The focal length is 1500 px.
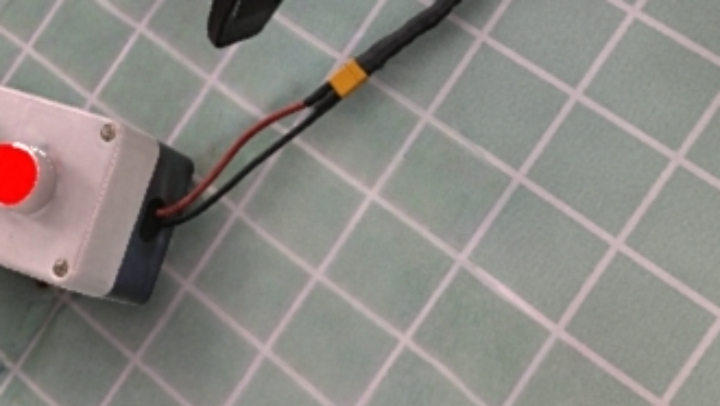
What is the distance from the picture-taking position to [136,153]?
1.879 ft

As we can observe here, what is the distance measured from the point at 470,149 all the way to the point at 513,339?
7.4cm

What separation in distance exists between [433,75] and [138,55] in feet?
0.440

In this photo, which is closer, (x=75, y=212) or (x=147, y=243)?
(x=75, y=212)

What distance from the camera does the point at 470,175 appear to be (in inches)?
22.69

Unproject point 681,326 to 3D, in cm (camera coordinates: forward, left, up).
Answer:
(53.8, -11.1, -4.3)

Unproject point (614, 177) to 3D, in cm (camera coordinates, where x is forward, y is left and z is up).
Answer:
(55.7, -9.2, 0.9)

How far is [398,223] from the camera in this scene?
58.3cm

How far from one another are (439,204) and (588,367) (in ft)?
0.273

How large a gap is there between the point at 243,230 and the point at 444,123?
3.63 inches

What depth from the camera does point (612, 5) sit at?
570mm

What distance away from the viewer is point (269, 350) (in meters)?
0.592

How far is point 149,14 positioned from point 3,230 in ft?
0.410

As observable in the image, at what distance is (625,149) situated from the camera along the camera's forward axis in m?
0.557

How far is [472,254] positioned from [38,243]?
0.164 m

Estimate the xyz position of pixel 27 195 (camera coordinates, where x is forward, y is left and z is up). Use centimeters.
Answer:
(55.6, 12.5, 0.3)

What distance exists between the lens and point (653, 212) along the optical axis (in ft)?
1.802

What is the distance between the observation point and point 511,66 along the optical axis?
57.9 cm

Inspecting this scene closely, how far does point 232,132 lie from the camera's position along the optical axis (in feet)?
2.022
